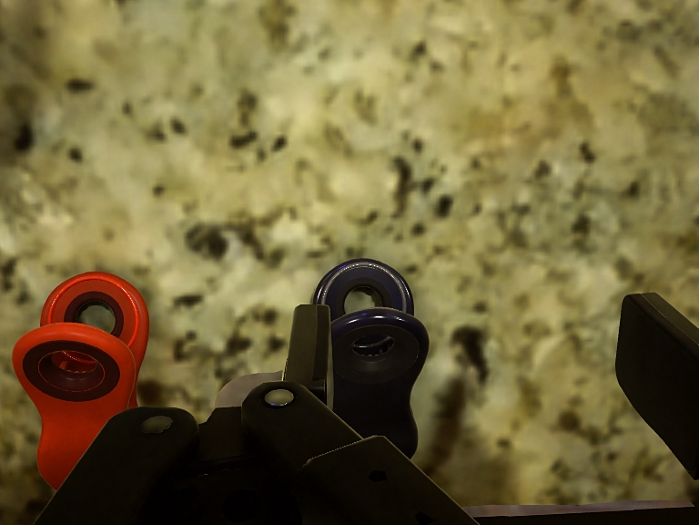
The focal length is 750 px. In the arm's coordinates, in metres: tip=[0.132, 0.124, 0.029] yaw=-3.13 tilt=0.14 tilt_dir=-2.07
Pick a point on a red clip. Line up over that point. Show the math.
Red clip: at (81, 362)
Spot straight below the gripper: (407, 249)
Error right in the image ~ -0.104 m
Error up in the image ~ -0.030 m
Image right, in the arm's axes = (cos(yaw), sin(yaw)) = (cos(-3.13), sin(-3.13)) = (-1.000, -0.012)
Image up, in the arm's axes = (-sin(yaw), cos(yaw)) = (0.012, -1.000)
Move = error right * image right + error up * image up = -0.104 * (-1.000, -0.012) + (-0.030) * (0.012, -1.000) = (0.104, 0.031) m
Target = tip + move = (0.132, 0.124) + (0.104, 0.031) = (0.236, 0.155) m
Distance to move = sqrt(0.104**2 + 0.031**2) = 0.109 m
Lined up before the move (within 0.02 m)? 0.109 >= 0.02, so no
